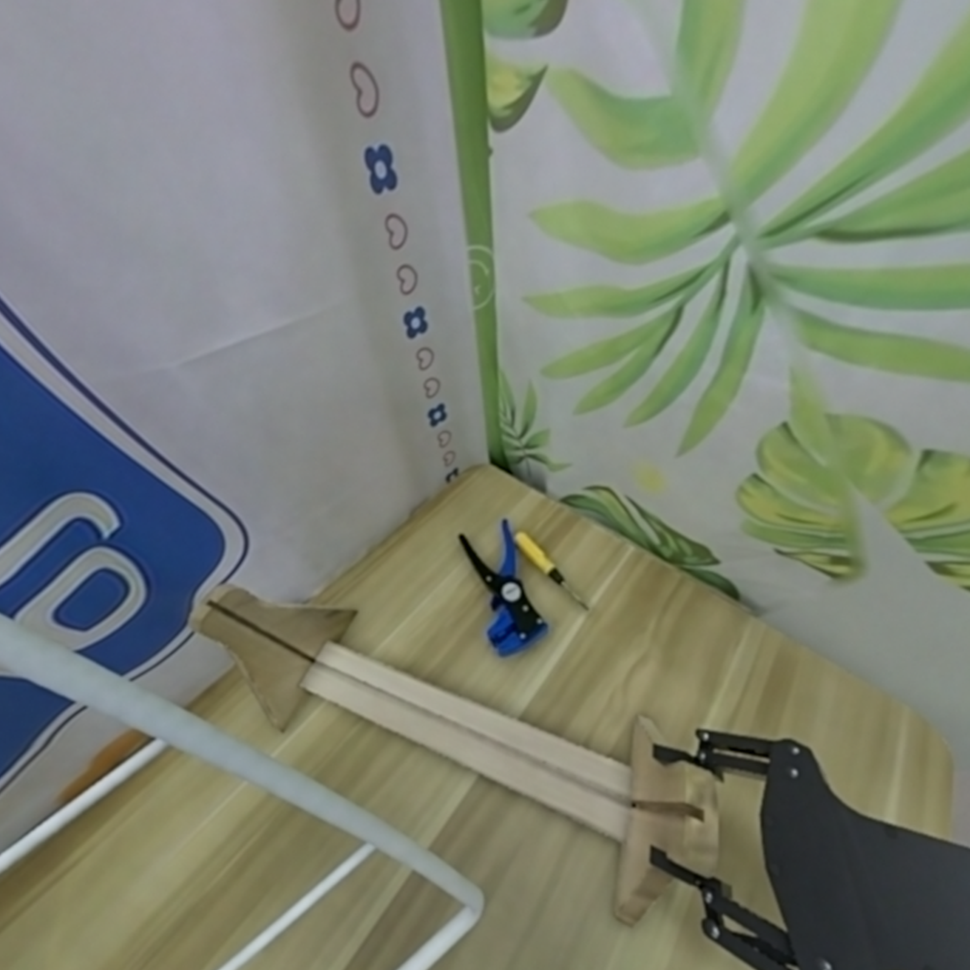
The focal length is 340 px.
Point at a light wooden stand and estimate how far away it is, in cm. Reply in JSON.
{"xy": [280, 646], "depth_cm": 34.2}
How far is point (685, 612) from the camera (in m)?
0.40
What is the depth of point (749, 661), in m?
0.36
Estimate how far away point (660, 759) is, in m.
0.21
